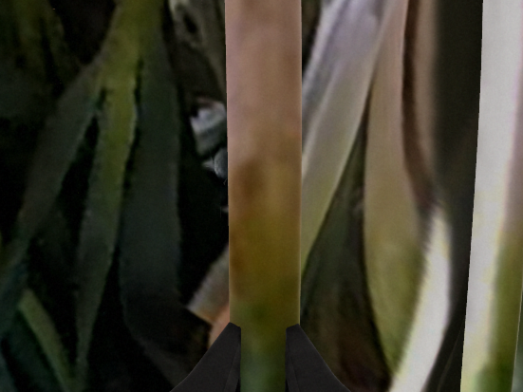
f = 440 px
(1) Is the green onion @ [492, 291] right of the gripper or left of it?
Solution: Going by the photo, right.
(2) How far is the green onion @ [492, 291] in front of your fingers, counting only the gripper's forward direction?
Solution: The green onion @ [492, 291] is 1.7 inches ahead.
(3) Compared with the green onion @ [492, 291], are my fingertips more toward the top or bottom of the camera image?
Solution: The fingertips are nearer the bottom of the camera image than the green onion @ [492, 291].
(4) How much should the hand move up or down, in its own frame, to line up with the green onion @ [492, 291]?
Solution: The gripper should go 0.6 inches down.
